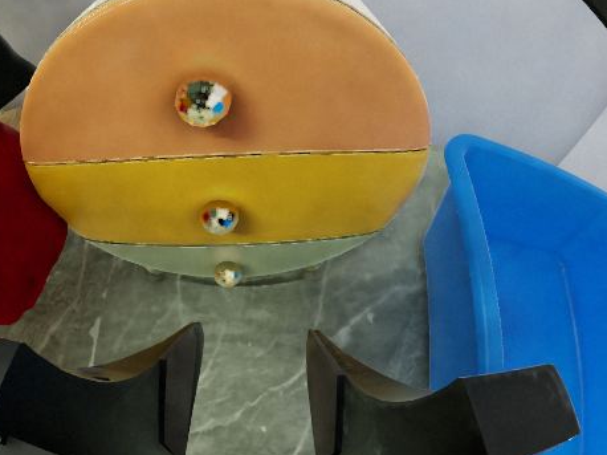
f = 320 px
Does the extended centerline of the gripper come within 50 millimeters of the rounded drawer cabinet @ column 232, row 85? (Y/N)

N

At what distance from the camera does pixel column 370, row 325 appear in mm?

289 millimeters

how far till the fingertips are even with the rounded drawer cabinet @ column 232, row 85
(in mm)

39 millimeters

